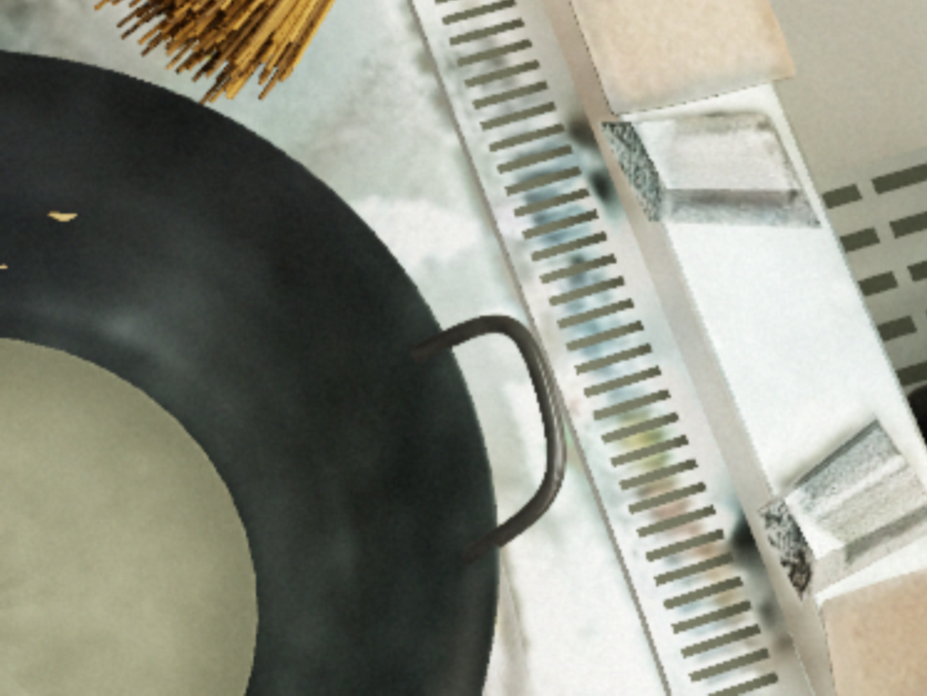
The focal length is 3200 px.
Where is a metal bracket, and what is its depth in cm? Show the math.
Location: (833, 515)
Edges: (777, 557), (911, 467)
Size in pixels = √((911 − 777)² + (557 − 467)²) = 161 px
Physical size ≈ 7.4 cm
Depth = focal length × physical size / size in pixels = 3200 × 7.4 / 161 = 147.1 cm
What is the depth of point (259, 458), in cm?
138.5
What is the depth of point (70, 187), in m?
1.391
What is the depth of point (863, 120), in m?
2.456
